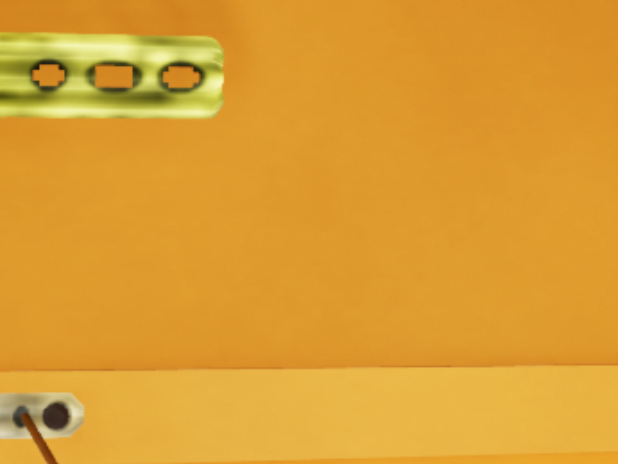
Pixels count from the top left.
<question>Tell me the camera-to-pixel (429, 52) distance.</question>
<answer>Roughly 26.8 centimetres.</answer>
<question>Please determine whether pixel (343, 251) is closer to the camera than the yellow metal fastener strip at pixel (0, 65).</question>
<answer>No.</answer>
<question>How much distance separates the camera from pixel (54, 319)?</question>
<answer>Roughly 25.3 centimetres.</answer>
